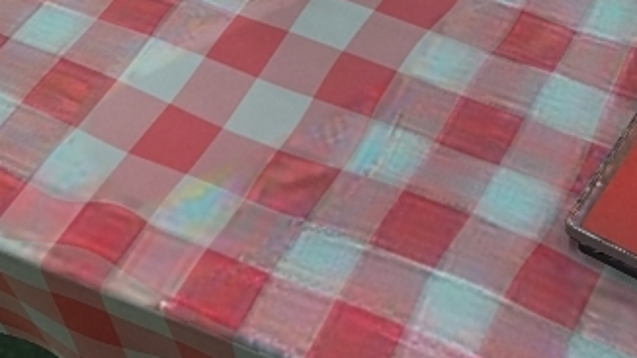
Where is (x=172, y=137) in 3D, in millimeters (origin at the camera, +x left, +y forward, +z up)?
(66, 597, 19)

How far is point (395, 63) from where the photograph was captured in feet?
2.02

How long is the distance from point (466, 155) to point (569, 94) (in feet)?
0.20

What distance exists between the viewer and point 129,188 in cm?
58.1

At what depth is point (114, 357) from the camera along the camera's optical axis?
614 mm

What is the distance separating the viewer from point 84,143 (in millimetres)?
597

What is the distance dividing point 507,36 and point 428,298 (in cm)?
15.4

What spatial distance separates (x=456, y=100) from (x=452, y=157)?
0.03 metres

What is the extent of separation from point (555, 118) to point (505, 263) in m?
0.08

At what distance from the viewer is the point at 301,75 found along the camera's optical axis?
0.61 m

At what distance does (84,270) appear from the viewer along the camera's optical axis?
555 millimetres

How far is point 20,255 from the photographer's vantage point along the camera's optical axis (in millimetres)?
564

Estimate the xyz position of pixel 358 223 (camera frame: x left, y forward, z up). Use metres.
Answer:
(-0.017, 0.559, -0.019)

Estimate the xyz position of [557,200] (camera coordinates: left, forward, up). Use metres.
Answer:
(-0.103, 0.563, -0.009)

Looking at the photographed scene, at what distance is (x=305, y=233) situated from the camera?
559 millimetres

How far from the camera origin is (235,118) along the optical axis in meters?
0.60

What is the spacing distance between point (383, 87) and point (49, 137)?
0.510 ft
